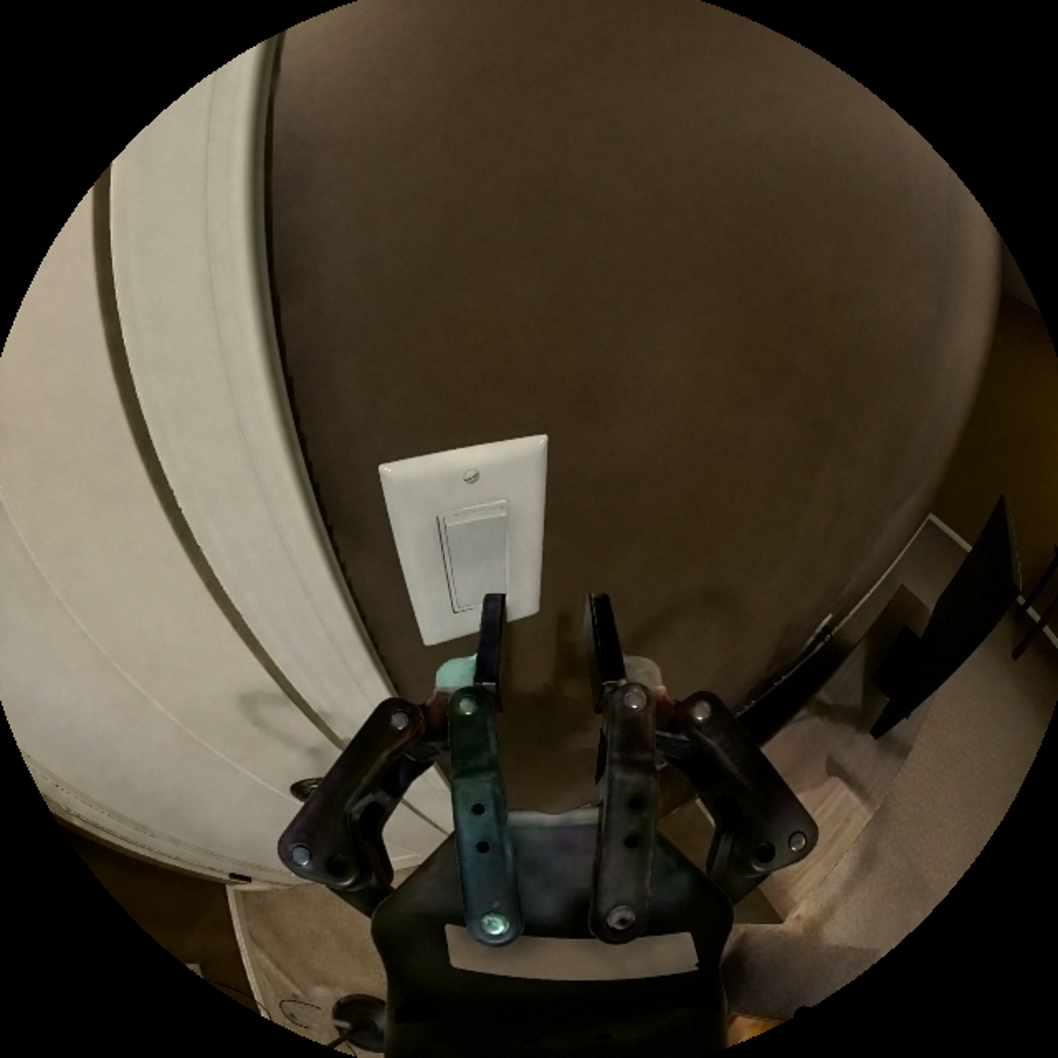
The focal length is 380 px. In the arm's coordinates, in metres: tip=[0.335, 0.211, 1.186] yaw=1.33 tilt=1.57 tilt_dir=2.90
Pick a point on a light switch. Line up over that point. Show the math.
Light switch: pixel (485, 534)
Spot straight below the gripper: (524, 852)
Offset right in the image: about -0.026 m
Offset up in the image: about 0.045 m
Image right, in the arm's axes = (cos(yaw), sin(yaw)) = (cos(1.33), sin(1.33)) = (0.238, 0.971)
Image up, in the arm's axes = (-sin(yaw), cos(yaw)) = (-0.971, 0.238)
Move = offset right * image right + offset up * image up = -0.026 * (0.238, 0.971) + 0.045 * (-0.971, 0.238) = (-0.050, -0.015) m
Goal = tip + move = (0.335, 0.211) + (-0.050, -0.015) = (0.285, 0.196) m
Length of the move = sqrt((-0.050)^2 + (-0.015)^2) = 0.052 m
Already lined up (within 0.02 m)? 0.052 >= 0.02, so no
